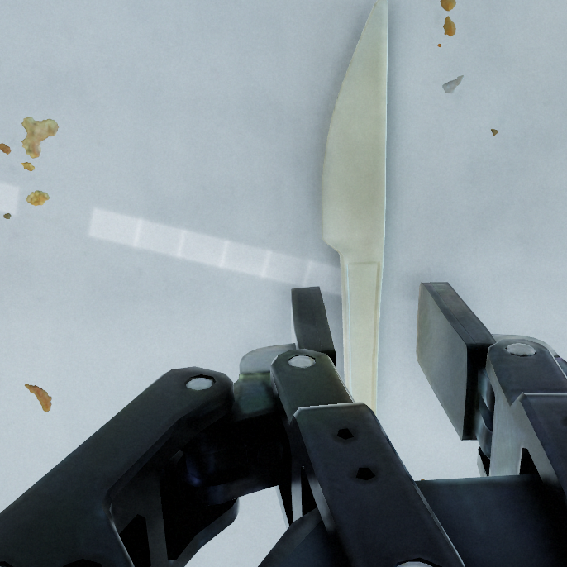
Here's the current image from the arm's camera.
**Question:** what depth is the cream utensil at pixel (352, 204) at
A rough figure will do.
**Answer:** Roughly 18 centimeters.

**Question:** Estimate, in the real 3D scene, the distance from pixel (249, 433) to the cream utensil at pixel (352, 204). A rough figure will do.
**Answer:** Roughly 8 centimeters.

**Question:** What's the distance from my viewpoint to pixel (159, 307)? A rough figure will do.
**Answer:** Roughly 19 centimeters.

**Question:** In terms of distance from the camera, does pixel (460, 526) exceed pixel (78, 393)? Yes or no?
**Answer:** No.

